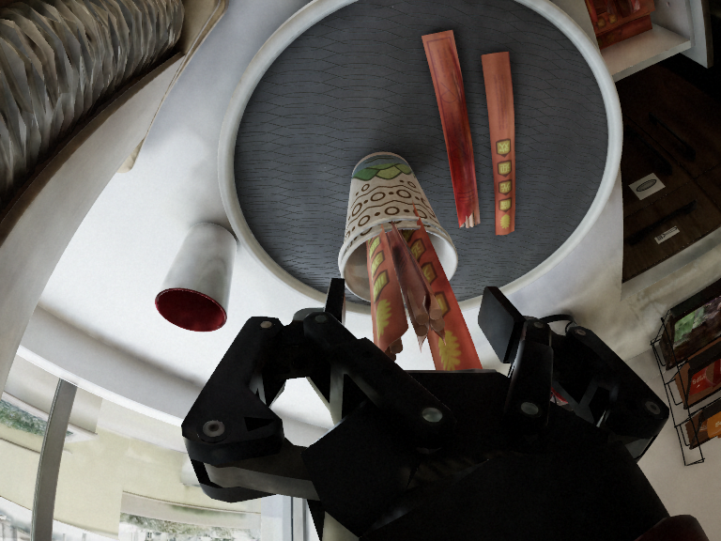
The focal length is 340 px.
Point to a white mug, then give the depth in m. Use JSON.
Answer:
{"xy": [207, 274], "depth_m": 0.335}

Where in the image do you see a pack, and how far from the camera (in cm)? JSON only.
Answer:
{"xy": [443, 72], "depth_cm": 23.8}

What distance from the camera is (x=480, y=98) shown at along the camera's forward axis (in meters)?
0.260

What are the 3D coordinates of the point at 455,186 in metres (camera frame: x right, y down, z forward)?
(0.099, -0.087, 0.333)

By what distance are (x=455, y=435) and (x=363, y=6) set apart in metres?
0.270

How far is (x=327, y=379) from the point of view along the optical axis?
118mm

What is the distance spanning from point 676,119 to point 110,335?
5.424 ft

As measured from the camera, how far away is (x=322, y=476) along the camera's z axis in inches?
2.41

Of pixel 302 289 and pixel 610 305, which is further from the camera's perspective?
pixel 610 305

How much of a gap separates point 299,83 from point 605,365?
0.912 ft

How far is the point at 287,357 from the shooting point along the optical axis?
0.110 metres

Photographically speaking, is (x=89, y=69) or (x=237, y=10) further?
(x=237, y=10)

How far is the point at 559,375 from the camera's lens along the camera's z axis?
116 millimetres

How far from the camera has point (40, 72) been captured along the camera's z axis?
7.1 cm

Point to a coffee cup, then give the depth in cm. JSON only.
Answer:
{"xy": [372, 206], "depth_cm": 24.2}

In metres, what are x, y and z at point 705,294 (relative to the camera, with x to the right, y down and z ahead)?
(0.964, 0.067, 0.586)

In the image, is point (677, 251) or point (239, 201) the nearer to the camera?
point (239, 201)

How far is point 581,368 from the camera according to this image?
11.7 centimetres

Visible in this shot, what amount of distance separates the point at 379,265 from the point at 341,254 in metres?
0.069

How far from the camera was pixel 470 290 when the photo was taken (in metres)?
0.479

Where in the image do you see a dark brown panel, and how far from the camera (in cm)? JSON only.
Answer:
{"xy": [683, 226], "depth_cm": 53.9}
